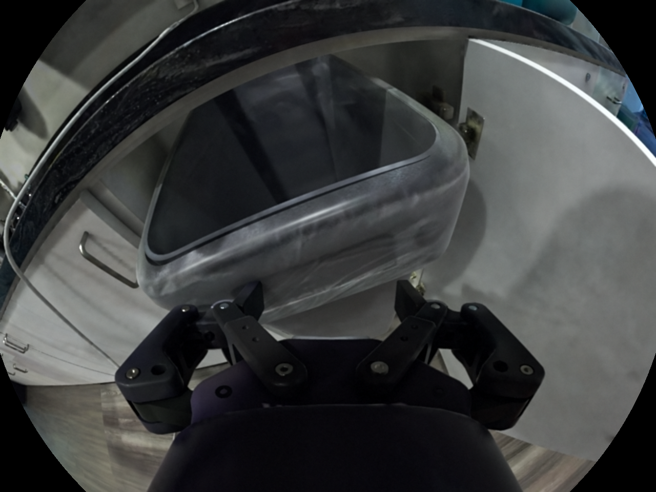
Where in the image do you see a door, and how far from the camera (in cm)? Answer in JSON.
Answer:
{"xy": [85, 353], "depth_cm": 42.4}

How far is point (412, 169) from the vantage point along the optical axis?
0.412 feet

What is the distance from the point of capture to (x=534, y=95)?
0.111 m

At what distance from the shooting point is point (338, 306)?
0.292 m

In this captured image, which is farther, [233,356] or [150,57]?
[150,57]

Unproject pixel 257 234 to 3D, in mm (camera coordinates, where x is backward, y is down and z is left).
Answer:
(-126, -6, 39)

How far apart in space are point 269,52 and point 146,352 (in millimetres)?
188

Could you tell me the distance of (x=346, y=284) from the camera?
181mm

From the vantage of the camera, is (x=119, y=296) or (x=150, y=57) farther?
(x=150, y=57)

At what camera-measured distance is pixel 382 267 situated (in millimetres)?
174

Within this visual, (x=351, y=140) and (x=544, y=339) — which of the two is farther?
(x=351, y=140)

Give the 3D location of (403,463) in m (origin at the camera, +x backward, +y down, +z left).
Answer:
(-0.017, 0.024, -0.008)

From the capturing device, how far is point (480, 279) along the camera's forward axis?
31.0 cm

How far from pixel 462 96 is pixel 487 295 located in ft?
0.916

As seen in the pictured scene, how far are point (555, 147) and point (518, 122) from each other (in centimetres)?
4.4

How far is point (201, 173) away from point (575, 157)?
40.5cm

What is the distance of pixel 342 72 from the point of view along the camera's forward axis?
0.908 ft

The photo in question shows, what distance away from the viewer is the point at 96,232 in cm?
18.5
